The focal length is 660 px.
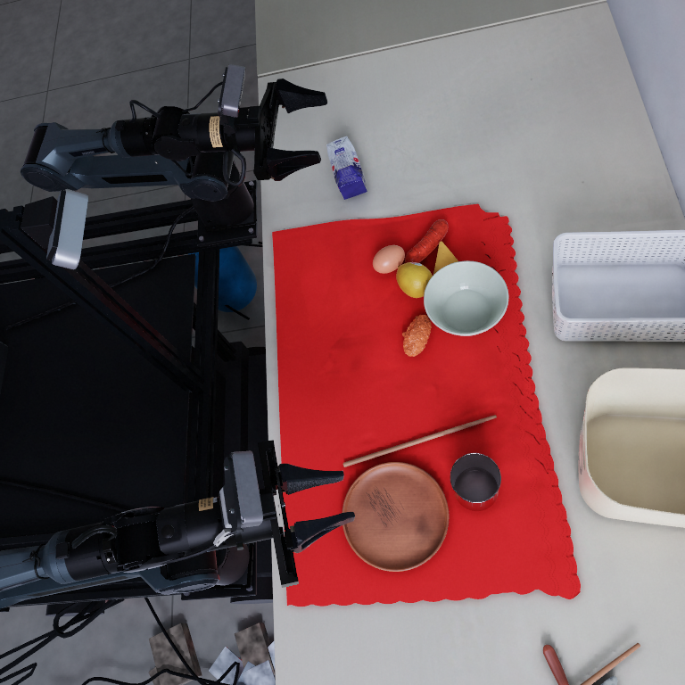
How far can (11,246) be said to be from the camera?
701 millimetres

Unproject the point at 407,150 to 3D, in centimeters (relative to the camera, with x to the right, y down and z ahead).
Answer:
(12.0, -35.6, 121.8)

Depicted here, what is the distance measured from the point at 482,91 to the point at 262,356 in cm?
85.4

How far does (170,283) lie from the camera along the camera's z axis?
3.977 feet

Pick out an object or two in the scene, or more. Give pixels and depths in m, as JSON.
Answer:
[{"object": "light green bowl", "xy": [457, 295], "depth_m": 1.064}, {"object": "white basket", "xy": [639, 301], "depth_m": 1.010}, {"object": "red brown sausage", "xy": [441, 230], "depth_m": 1.101}, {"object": "yellow lemon", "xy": [420, 277], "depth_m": 1.042}, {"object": "metal cup", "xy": [477, 492], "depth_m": 0.939}, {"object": "brown wooden plate", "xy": [396, 505], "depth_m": 0.949}]

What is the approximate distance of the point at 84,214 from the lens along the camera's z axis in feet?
2.28

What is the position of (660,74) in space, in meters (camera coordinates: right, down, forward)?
(0.516, -0.435, 1.067)

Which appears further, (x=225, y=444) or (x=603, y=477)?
(x=225, y=444)

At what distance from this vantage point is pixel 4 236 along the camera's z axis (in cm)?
68.4

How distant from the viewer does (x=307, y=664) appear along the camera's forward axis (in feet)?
2.95

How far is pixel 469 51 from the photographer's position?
1.28 m

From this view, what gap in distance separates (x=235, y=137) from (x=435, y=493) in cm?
59.9

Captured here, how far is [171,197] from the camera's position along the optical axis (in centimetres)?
227.6

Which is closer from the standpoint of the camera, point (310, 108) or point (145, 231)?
point (310, 108)

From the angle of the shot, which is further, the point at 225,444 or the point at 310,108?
the point at 225,444

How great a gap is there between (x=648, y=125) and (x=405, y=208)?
0.44m

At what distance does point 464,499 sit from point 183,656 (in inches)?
43.05

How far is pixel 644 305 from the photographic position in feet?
3.30
